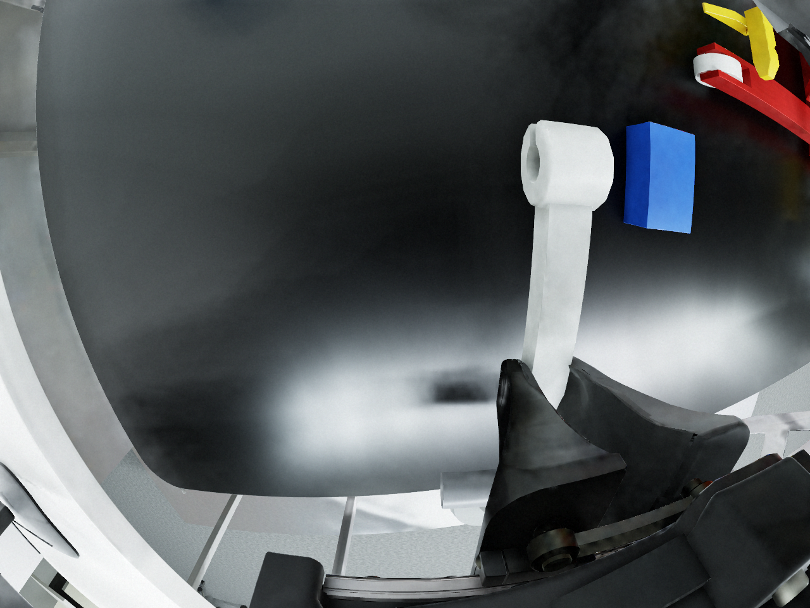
Query: Project the fingertip-to-leg seen at (x=715, y=68) vector onto the approach axis: how long is it?
Result: Approx. 2.2 centimeters
Query: From the camera's perspective on the wrist, up or down to point at the leg seen at (x=715, y=68)?
Result: Up
Query: what's the in-plane offset to the blue block from the tool tip's line
Result: Right by 6.3 centimeters and up by 9.0 centimeters
Query: How much more forward travel do the fingers need to be level with the blue block?
Result: Approx. 2.3 centimeters
Query: Which side of the fingers is the leg seen at (x=715, y=68) on, and how far over?
Result: Right by 9.4 centimeters
